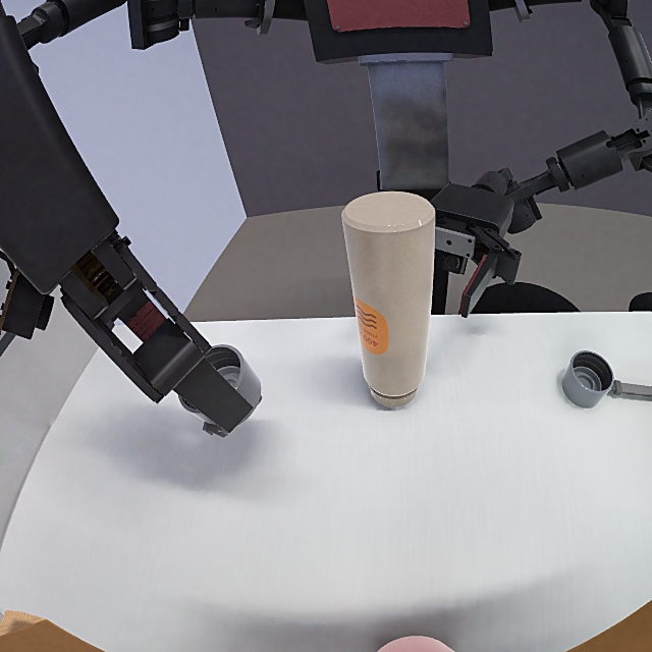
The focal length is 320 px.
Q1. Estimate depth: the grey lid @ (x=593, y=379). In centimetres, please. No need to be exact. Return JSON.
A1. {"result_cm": 25}

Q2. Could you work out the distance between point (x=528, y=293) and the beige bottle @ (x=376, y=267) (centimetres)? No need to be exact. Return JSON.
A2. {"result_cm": 83}

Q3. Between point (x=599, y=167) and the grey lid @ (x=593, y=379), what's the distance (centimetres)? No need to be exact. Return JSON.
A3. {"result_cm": 32}

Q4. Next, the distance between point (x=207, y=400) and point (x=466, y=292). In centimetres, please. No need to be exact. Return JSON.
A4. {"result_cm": 20}

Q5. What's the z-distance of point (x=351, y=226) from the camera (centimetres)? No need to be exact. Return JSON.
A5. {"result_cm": 17}

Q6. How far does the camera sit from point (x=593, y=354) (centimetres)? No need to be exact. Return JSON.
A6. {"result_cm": 25}

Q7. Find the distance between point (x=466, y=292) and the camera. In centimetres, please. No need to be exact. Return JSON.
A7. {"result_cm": 23}

